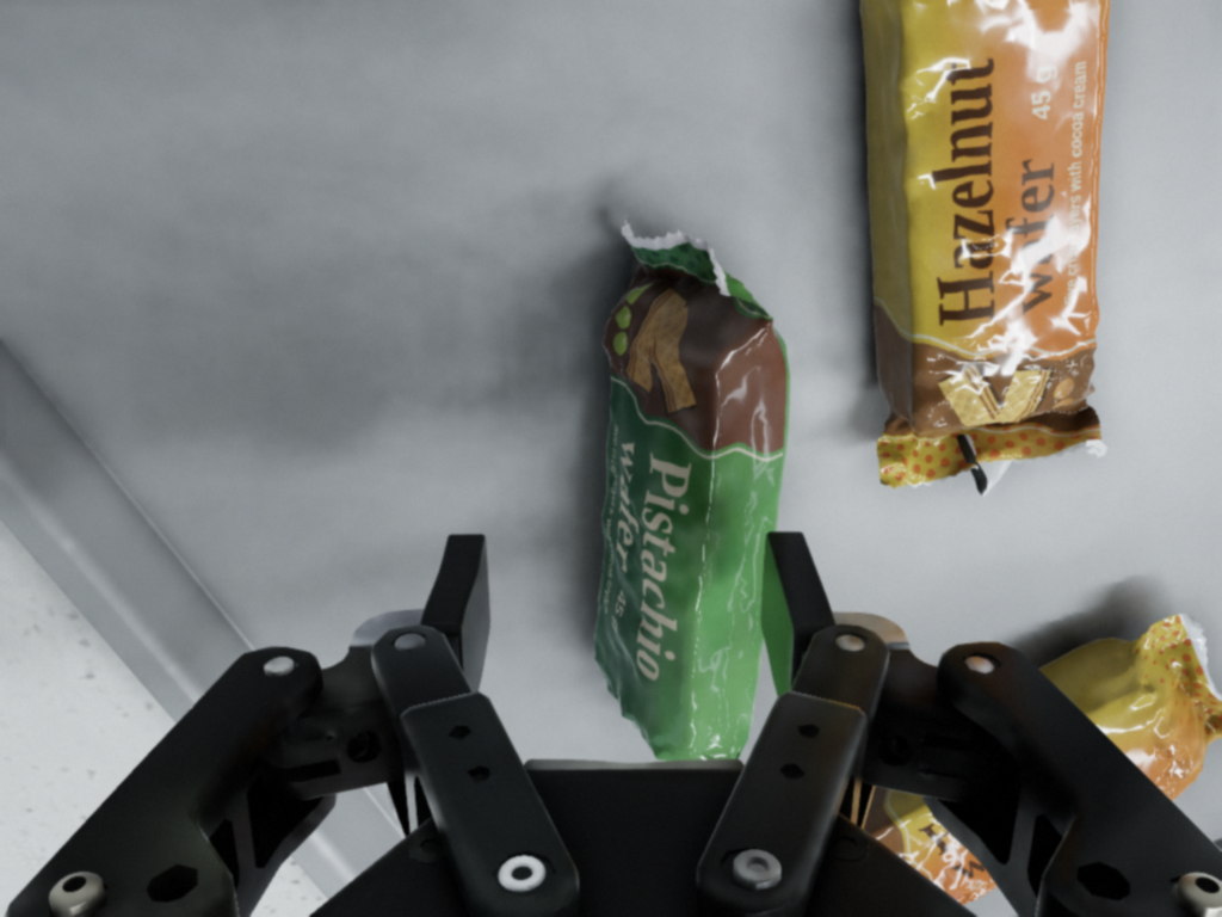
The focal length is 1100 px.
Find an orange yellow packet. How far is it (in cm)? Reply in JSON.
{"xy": [991, 362], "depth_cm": 22.5}
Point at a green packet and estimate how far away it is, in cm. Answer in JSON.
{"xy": [734, 425], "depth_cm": 21.8}
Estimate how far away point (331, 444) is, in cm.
26.2
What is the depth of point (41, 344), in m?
0.252
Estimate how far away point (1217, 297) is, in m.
0.248
